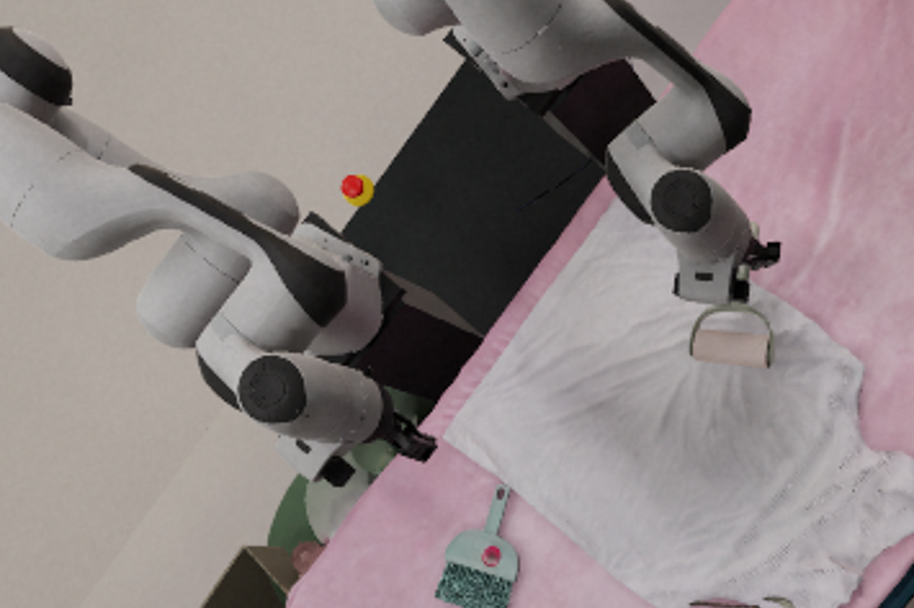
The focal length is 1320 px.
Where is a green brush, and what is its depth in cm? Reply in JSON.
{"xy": [477, 557], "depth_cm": 190.5}
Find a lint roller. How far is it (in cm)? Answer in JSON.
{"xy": [709, 343], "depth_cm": 176.1}
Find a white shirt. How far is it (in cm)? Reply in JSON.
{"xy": [572, 395], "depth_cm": 190.6}
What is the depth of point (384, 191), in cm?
266.3
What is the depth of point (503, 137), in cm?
260.8
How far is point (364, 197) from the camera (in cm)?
245.2
